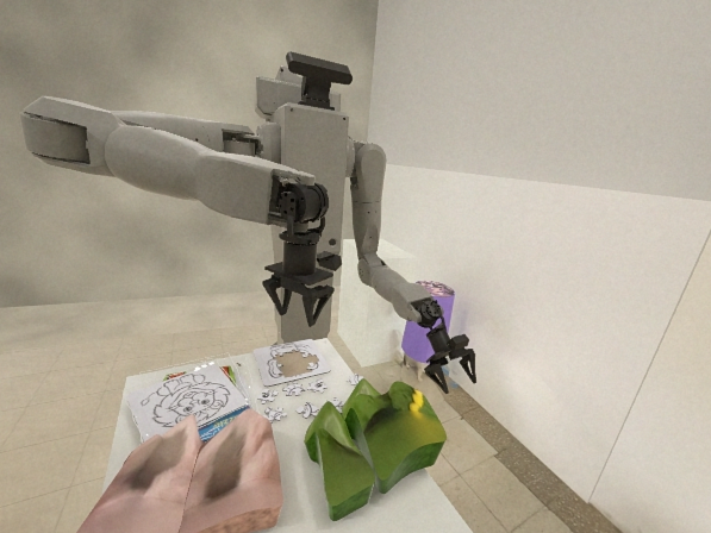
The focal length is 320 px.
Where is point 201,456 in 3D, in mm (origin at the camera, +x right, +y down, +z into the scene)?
(-198, 249, 430)

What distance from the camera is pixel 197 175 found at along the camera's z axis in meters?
0.53

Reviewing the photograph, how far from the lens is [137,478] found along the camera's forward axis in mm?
370

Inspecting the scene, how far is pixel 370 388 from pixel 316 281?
20.4 centimetres

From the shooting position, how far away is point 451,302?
1.92m

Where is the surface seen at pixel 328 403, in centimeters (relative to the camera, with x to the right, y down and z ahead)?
(-4.0, 21.2, 49.2)

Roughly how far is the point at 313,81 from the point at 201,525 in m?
0.95

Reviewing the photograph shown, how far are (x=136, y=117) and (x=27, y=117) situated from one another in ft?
0.62

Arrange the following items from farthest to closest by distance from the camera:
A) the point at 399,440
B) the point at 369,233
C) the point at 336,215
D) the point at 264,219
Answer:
the point at 369,233
the point at 336,215
the point at 264,219
the point at 399,440

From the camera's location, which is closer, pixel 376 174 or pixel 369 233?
pixel 376 174

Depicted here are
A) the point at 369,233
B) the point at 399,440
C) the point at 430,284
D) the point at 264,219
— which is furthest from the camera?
the point at 430,284

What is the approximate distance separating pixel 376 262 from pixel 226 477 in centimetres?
94.3

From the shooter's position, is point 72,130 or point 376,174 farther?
point 376,174

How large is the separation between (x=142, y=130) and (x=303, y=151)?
1.461 ft

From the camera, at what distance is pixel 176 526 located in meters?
0.34

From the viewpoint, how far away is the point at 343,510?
0.37m

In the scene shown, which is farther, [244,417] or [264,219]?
[264,219]

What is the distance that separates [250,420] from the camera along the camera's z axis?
0.46 meters

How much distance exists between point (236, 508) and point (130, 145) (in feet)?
1.75

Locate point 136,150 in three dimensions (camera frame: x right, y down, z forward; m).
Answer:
(-0.337, -0.179, 0.535)

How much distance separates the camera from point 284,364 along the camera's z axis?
25.88 inches

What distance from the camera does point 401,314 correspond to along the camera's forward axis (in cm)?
99.0

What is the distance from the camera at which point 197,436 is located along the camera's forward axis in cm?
44.1
